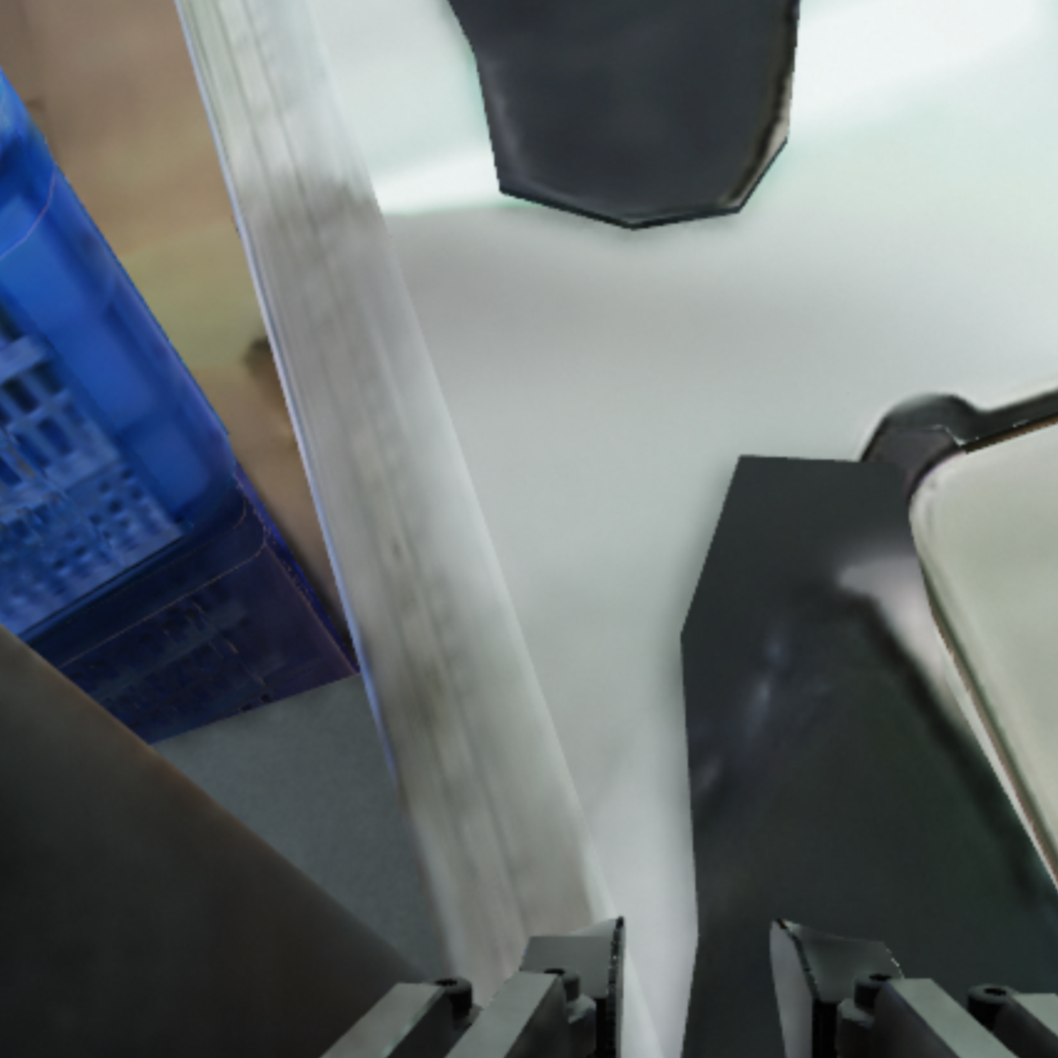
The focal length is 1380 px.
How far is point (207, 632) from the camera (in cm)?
93.6
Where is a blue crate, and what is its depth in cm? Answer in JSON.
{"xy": [247, 555], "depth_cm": 87.2}
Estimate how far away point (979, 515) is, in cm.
29.9
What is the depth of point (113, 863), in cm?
23.4
